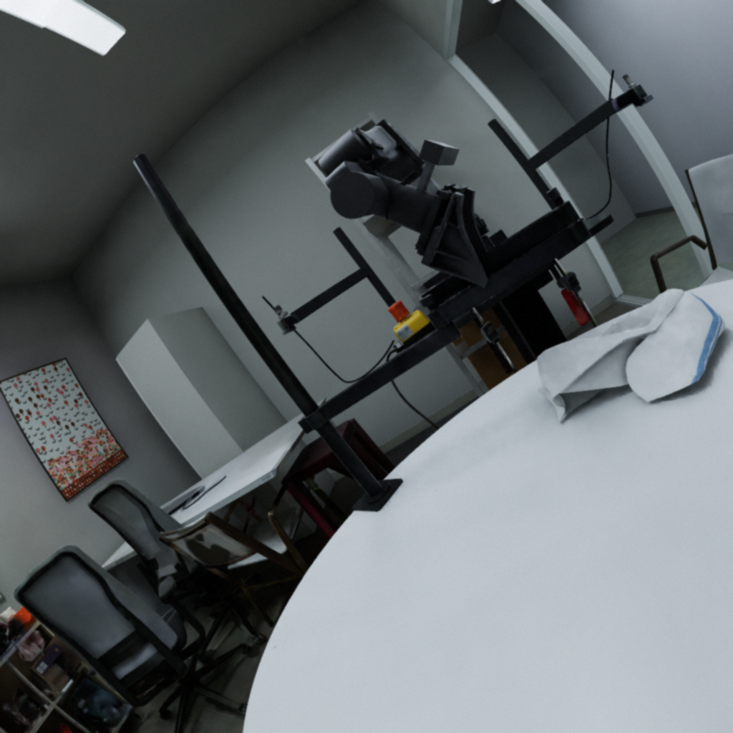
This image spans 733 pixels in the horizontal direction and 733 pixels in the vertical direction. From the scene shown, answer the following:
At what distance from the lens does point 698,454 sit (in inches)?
9.52

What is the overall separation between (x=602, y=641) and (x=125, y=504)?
182.6cm

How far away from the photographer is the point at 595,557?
0.808 feet

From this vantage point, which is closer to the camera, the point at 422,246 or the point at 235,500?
the point at 422,246

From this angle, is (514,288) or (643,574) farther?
(514,288)

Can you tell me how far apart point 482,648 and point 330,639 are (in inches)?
7.82

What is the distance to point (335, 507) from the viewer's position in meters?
1.73

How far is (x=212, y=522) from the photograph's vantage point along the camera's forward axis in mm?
1206

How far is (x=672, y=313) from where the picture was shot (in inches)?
14.11

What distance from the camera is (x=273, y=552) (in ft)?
4.35

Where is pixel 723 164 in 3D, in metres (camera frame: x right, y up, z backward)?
(1.098, 0.622, -0.653)

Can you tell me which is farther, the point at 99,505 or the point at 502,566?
the point at 99,505

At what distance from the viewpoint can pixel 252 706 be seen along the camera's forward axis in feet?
0.95

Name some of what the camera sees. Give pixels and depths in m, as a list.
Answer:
- desk chair [91, 627]: 0.942 m
- black vertical post [177, 223]: 0.549 m
- white cloth [665, 360]: 0.336 m

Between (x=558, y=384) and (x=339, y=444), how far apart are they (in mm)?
351

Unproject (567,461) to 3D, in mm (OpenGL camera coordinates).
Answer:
(234, -110, -384)

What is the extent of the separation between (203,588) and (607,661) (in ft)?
6.62

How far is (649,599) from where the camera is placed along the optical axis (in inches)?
6.91
